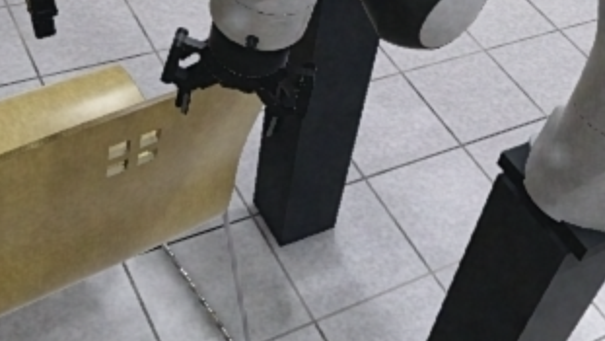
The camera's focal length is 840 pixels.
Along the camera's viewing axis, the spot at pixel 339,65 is 1.51 meters out.
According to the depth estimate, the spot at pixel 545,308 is 1.11 meters from the camera.
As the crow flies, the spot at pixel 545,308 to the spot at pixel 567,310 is 0.07 meters.
